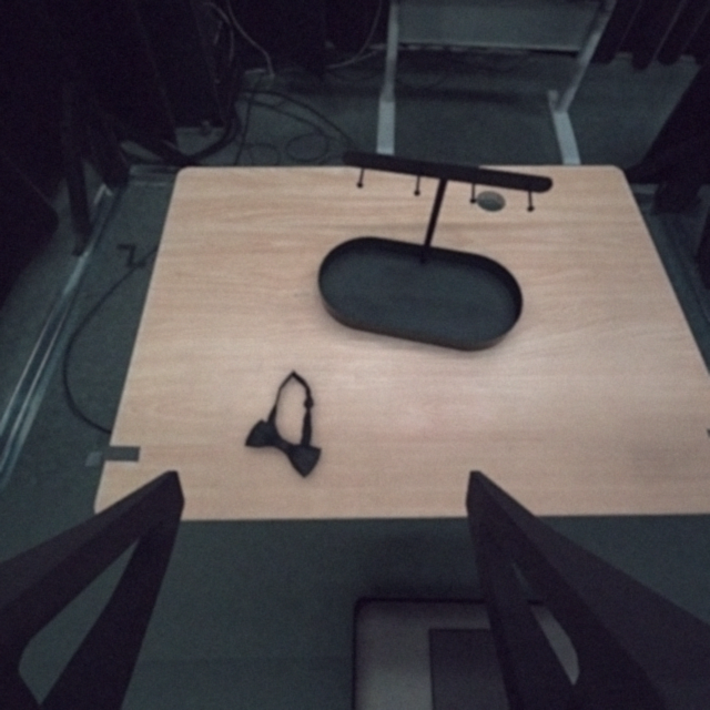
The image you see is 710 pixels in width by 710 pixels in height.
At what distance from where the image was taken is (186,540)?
1061 mm

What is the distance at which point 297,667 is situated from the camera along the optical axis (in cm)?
94.8

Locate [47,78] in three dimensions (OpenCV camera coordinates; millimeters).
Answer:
(-1052, -946, 1435)

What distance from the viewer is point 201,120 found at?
1.664 m

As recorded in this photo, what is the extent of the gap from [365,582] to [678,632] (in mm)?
1089

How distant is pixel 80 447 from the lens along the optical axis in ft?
3.818

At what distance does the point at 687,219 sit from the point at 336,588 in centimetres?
175.0

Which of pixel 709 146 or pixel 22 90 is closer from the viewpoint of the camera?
pixel 709 146

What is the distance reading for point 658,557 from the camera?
1.051 metres

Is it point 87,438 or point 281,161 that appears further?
point 281,161

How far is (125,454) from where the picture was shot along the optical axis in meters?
0.526

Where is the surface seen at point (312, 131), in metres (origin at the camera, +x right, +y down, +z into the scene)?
(-0.179, -0.937, 1.761)

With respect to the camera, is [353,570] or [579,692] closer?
[579,692]

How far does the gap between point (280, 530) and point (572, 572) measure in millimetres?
1102

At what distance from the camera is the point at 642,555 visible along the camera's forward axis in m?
1.053

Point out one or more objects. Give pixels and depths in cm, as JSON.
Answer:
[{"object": "black oval holder", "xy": [379, 302], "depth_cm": 62.9}]

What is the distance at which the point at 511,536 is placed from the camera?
9.6 cm

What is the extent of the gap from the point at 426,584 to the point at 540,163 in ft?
5.207
